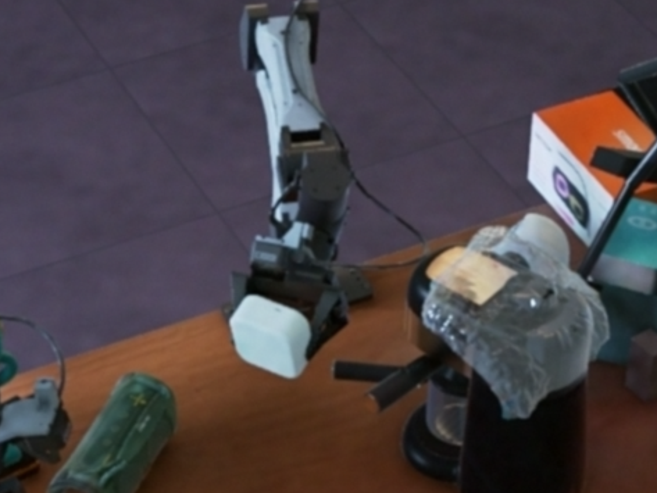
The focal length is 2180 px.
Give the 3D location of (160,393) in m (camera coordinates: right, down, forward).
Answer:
(-0.201, 0.176, 2.603)

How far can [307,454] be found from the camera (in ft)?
8.783

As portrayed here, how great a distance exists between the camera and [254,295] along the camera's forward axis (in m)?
2.562

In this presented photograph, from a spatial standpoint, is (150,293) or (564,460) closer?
(564,460)

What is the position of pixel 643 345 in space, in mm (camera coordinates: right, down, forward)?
(391, 123, 2714)

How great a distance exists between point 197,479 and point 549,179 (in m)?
0.721

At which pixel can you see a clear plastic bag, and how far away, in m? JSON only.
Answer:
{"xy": [493, 290], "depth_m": 2.442}

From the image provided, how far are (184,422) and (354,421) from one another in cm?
21.4

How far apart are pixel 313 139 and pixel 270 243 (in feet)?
0.646

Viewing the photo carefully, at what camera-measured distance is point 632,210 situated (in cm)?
278.0

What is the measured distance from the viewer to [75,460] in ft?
8.339

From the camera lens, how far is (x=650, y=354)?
2.701 meters

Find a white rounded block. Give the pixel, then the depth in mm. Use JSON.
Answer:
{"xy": [268, 327], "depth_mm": 2456}

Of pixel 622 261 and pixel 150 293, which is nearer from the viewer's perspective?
pixel 622 261

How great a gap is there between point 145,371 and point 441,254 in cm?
46.4

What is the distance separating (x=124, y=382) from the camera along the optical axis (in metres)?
2.645

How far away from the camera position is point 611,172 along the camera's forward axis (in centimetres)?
259.1

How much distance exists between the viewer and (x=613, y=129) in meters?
3.003

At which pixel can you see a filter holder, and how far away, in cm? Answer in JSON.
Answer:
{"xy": [385, 395], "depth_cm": 250.1}
